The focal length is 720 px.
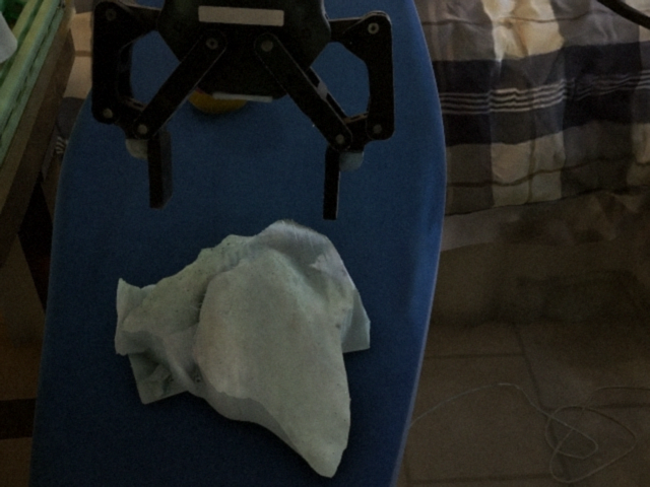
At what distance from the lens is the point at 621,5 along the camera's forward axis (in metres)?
0.313

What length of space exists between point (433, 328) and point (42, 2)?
1.083 metres

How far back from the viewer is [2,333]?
1.671m

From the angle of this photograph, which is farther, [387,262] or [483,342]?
[483,342]

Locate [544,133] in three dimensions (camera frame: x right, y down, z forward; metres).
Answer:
(0.404, -0.202, 1.327)

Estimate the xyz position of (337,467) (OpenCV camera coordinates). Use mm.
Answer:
(7, 117, 376)

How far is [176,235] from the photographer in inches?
20.83

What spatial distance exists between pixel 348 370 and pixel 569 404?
1.251 meters

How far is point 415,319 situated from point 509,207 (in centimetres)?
104.4

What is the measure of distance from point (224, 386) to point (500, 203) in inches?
44.07

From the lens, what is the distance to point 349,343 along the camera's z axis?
0.440 m

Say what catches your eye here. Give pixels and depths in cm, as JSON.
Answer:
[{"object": "cloth", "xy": [181, 334], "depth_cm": 40.0}]

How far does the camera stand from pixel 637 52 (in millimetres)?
1325

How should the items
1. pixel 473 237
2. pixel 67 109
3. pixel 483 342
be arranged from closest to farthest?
pixel 67 109
pixel 473 237
pixel 483 342

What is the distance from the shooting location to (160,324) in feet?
1.315

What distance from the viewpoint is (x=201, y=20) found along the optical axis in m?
0.339

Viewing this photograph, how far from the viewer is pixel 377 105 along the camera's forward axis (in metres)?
0.349
